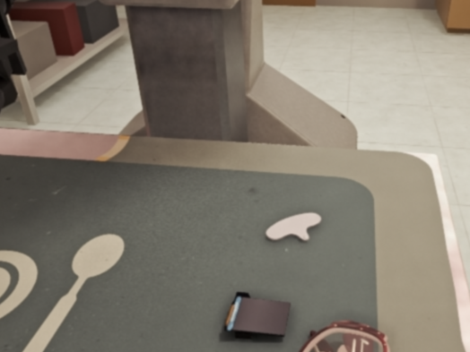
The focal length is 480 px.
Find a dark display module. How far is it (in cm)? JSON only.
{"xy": [267, 318], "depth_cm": 27.2}
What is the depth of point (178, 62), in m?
0.61
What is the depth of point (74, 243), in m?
0.33
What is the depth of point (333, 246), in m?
0.33
